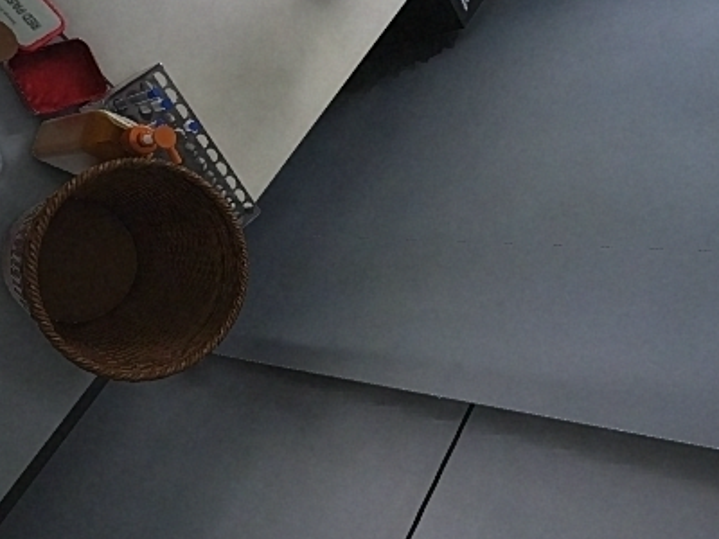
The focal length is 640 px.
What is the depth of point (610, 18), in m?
1.600
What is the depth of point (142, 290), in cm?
100.4
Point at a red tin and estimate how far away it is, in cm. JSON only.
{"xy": [45, 67], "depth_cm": 90.1}
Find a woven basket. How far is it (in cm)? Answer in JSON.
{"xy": [151, 277], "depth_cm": 100.3}
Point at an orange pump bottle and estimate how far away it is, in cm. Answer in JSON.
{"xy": [99, 130], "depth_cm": 79.0}
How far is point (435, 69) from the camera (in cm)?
194.3
